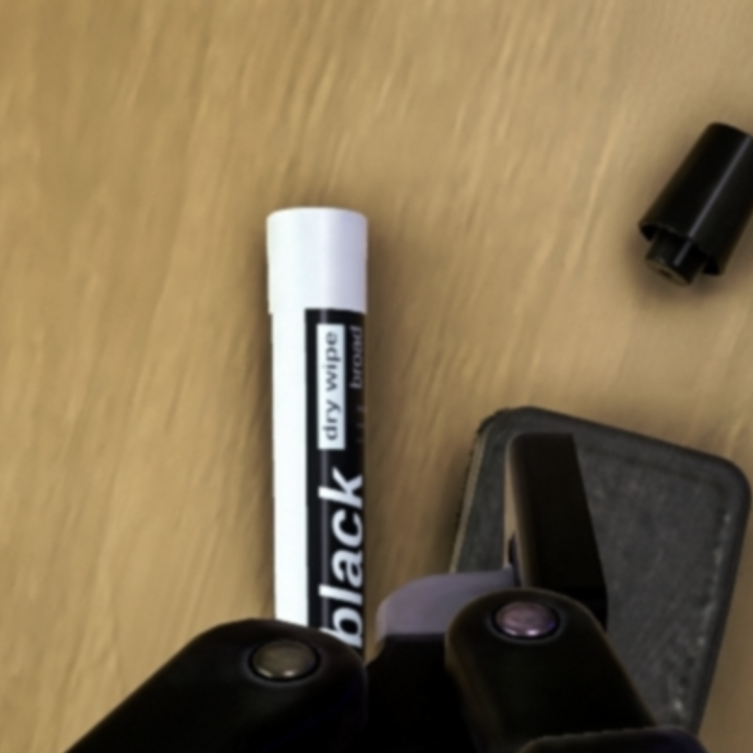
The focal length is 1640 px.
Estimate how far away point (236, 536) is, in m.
0.31
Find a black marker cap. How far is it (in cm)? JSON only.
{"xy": [677, 221], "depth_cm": 29.2}
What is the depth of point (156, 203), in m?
0.31
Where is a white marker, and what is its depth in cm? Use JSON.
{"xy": [323, 542], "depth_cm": 29.0}
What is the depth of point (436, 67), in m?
0.31
